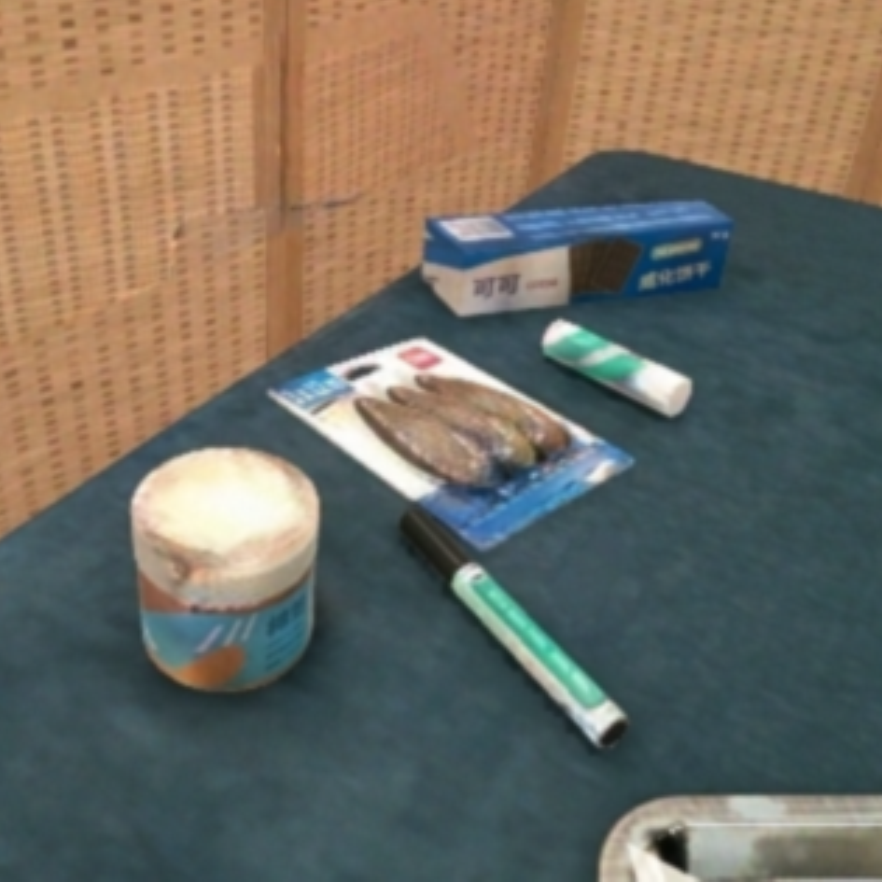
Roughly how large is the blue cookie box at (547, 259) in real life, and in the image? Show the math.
Real size ≈ 22.2 cm
Edges: (422, 268), (727, 248)
Apparent size = √((727 − 422)² + (268 − 248)²) = 306 px
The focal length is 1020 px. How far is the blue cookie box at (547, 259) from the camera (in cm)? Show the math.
Distance from the camera = focal length × real size / apparent size = 1020 × 22.2 / 306 = 74.0 cm
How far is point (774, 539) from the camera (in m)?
0.505
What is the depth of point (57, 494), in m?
1.139
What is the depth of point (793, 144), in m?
1.506
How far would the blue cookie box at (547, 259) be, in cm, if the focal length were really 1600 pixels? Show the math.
Distance from the camera = focal length × real size / apparent size = 1600 × 22.2 / 306 = 116.1 cm
